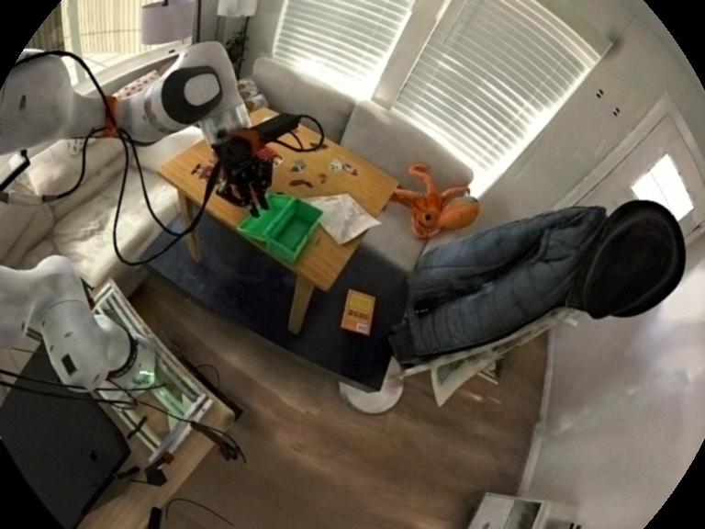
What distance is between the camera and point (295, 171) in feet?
2.51

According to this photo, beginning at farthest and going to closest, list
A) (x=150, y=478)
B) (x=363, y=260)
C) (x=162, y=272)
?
(x=363, y=260) → (x=162, y=272) → (x=150, y=478)

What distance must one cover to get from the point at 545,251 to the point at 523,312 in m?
0.17

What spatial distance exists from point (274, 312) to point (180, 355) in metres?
0.58

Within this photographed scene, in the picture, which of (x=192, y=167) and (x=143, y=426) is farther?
(x=192, y=167)

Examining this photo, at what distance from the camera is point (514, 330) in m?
0.60

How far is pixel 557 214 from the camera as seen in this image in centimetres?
50.1

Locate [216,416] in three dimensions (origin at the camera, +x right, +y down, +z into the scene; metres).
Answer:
(-0.370, 0.412, 0.590)

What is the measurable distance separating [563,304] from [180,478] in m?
1.07

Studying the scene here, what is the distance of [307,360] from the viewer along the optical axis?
1033 mm

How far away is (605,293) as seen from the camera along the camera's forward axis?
0.33 m

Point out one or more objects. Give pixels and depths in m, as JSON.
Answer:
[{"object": "blue jacket", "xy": [528, 272], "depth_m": 0.553}, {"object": "black hat", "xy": [634, 244], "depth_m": 0.273}, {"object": "green box", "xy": [277, 227], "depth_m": 0.595}, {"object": "thin orange book", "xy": [358, 320], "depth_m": 1.180}]

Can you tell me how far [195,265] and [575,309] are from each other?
132.7cm

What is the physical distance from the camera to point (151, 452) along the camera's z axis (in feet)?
1.51

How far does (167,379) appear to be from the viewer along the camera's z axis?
58.4 centimetres

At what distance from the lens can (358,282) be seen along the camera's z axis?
128.7cm

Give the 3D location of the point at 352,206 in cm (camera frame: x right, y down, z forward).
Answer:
(0.1, -16.2, 74.3)

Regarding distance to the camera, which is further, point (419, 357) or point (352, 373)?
point (352, 373)
